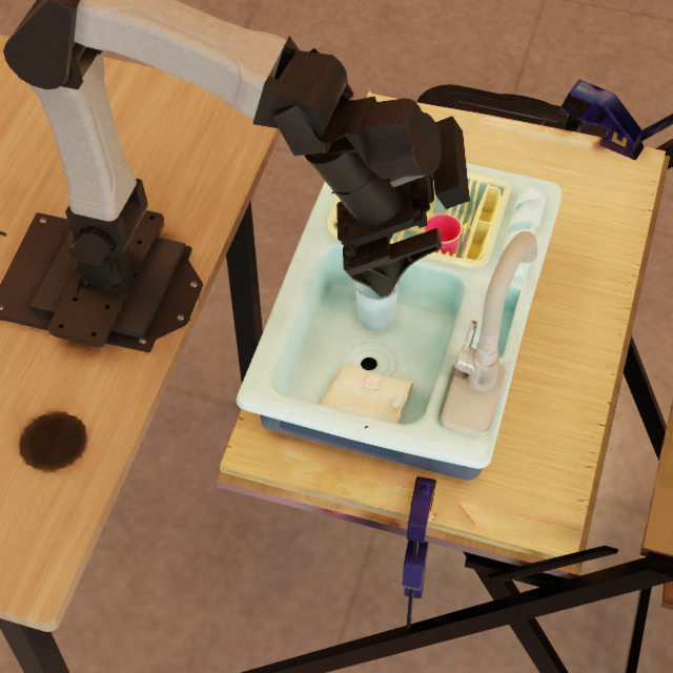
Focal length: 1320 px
farther target (pixel (466, 453), pixel (2, 230))	pixel (2, 230)
range offset pixel (83, 360) behind pixel (212, 79)	0.32 metres
pixel (209, 224) z-depth	1.63 metres
distance pixel (532, 186) to the yellow dish rack located at (480, 237)	0.09 metres
viewer distance to the yellow dish rack located at (480, 237)	1.51 metres
distance from camera to pixel (37, 626)	1.34 metres
distance from camera to pixel (532, 186)	1.52 metres
